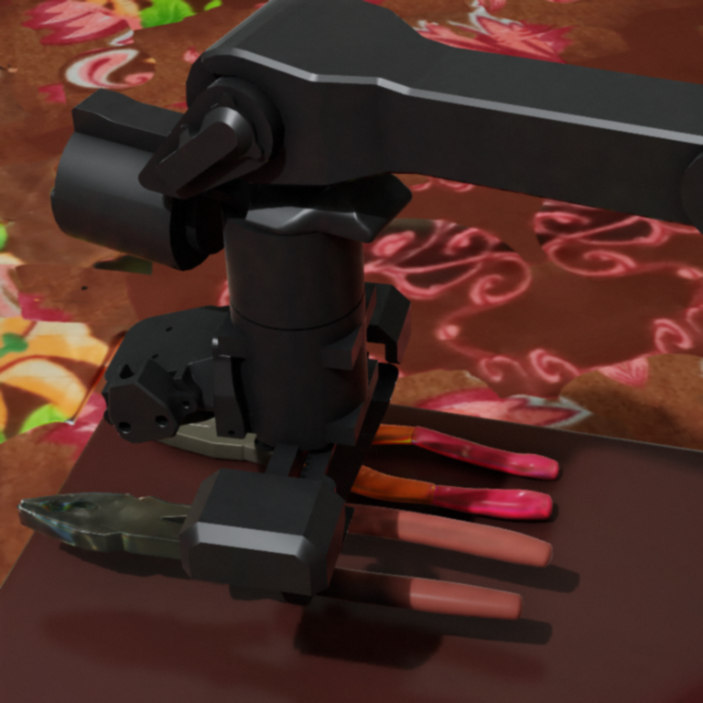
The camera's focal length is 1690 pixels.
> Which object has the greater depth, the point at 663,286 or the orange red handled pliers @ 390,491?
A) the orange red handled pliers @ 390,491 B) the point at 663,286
B
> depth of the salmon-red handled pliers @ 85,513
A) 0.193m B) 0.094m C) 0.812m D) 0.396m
C
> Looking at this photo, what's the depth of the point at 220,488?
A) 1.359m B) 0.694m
B
